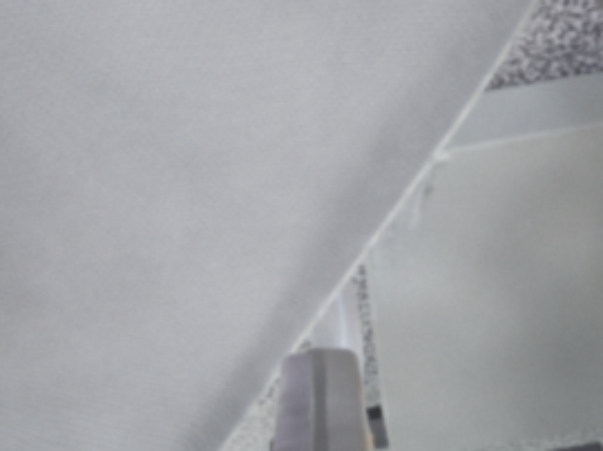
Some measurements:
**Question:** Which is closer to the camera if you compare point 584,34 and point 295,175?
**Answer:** point 295,175

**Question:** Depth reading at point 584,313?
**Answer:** 1323 millimetres

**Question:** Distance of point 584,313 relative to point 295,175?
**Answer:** 1061 millimetres

